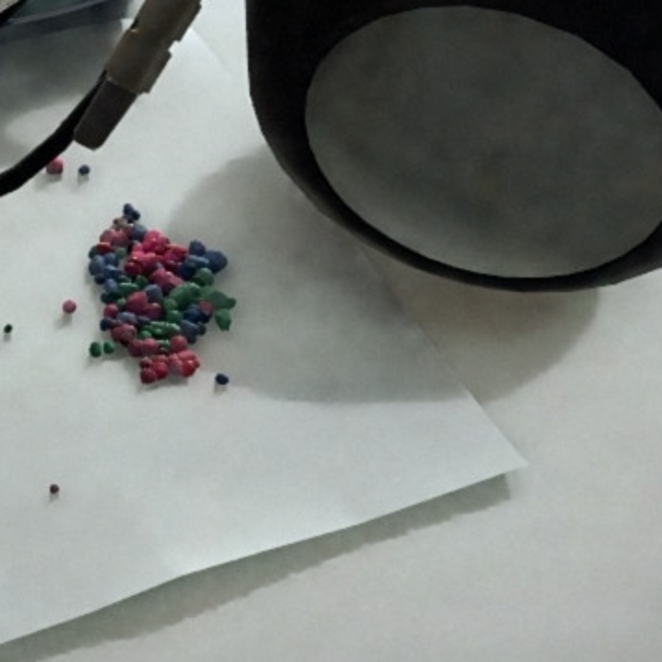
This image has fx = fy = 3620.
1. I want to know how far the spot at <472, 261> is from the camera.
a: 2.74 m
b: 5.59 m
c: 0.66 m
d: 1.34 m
c
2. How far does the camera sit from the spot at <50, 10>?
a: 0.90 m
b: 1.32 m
b
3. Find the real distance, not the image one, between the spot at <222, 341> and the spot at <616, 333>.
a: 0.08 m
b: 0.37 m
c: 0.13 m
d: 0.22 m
c
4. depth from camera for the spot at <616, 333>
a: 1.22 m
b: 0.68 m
a
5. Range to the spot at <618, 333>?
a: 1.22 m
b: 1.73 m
a
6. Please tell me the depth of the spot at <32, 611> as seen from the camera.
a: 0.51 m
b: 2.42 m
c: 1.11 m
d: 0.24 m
c
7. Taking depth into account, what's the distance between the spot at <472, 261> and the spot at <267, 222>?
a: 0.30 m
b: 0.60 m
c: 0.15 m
b
